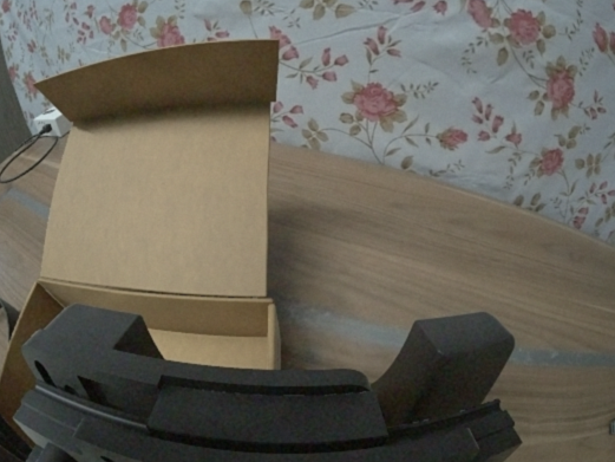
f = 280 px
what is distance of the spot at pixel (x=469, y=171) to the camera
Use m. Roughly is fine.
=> 0.38 m.
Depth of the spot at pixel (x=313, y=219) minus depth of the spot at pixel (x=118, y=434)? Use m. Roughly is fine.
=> 0.29 m.
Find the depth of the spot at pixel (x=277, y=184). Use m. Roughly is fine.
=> 0.35 m.
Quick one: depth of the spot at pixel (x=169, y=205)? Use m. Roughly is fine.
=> 0.17 m.
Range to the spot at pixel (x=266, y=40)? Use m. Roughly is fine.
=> 0.14 m.
